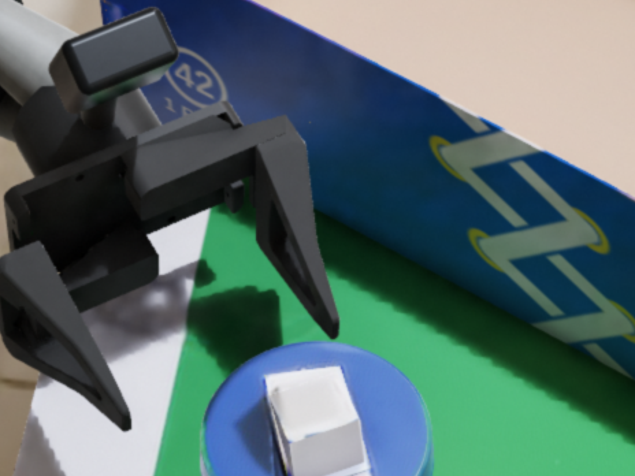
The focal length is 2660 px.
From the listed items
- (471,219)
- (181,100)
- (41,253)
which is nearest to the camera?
(41,253)

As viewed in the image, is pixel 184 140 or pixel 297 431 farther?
pixel 184 140

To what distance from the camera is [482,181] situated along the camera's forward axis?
1.10 meters

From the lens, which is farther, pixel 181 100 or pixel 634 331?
pixel 181 100

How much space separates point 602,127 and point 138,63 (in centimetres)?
28.4

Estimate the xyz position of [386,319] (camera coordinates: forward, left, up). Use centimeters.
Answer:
(115.2, -3.0, -3.5)

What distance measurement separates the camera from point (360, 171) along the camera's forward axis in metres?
1.15

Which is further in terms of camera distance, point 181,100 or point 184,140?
point 181,100

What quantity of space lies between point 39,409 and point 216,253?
110 millimetres

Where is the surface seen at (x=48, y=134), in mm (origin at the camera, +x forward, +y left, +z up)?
(1093, 110, 42)

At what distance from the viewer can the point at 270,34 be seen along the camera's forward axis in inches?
44.07

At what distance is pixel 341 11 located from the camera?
1262 millimetres

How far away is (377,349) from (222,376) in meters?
0.07

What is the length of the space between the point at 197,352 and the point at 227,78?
0.12m

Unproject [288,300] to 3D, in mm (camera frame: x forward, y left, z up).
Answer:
(1160, 13, -27)

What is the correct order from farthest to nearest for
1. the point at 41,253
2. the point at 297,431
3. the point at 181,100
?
the point at 181,100 > the point at 41,253 > the point at 297,431

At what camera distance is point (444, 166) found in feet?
3.63

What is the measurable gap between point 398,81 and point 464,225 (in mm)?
77

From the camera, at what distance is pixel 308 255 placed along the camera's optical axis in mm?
1066

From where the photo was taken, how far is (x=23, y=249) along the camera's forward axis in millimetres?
1045

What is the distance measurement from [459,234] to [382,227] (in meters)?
0.05

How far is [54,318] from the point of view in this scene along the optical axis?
104.0cm

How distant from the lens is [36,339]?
3.539ft
